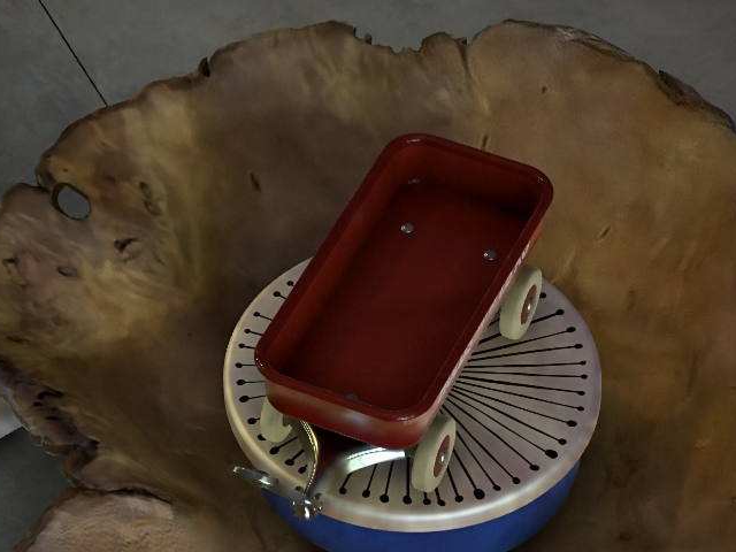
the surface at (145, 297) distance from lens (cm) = 94.4
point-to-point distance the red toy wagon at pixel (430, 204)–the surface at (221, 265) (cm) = 8.0
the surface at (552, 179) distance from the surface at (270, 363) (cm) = 15.8
